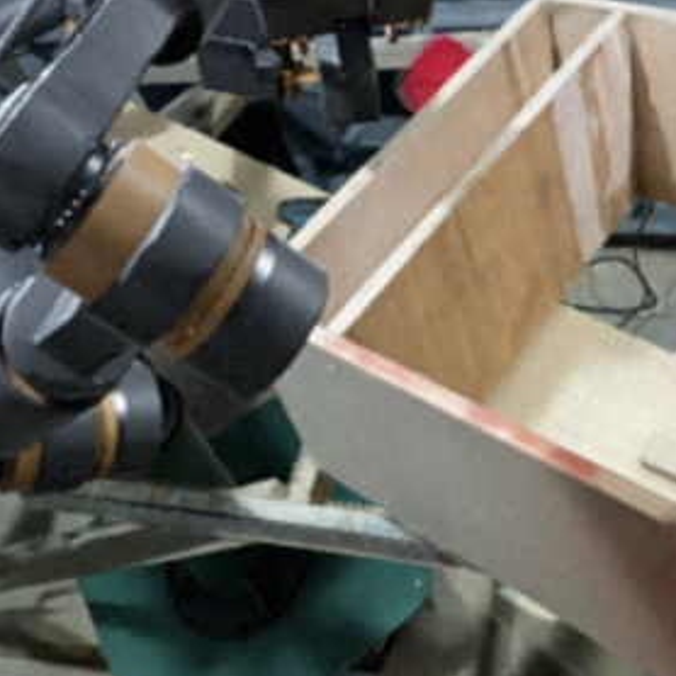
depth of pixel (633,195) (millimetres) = 1186
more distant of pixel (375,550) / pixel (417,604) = pixel (417,604)
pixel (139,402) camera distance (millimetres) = 702
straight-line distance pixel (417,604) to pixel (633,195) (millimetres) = 705
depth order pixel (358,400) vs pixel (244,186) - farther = pixel (244,186)
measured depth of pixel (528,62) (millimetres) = 1074
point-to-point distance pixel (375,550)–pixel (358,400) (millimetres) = 288
